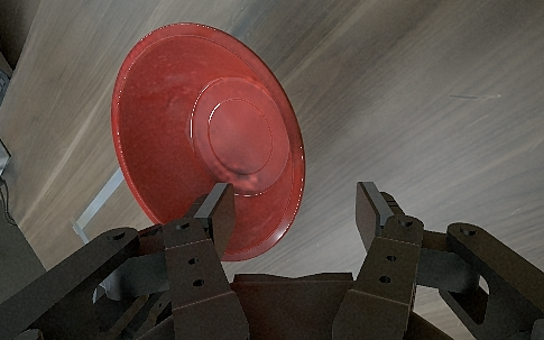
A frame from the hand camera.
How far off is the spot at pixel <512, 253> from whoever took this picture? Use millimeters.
86
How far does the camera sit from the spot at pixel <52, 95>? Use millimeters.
577
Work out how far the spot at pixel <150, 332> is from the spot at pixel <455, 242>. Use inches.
3.3
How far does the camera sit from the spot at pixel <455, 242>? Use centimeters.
9.5
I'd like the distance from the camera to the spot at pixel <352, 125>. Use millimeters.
318
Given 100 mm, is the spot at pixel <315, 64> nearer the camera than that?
No.
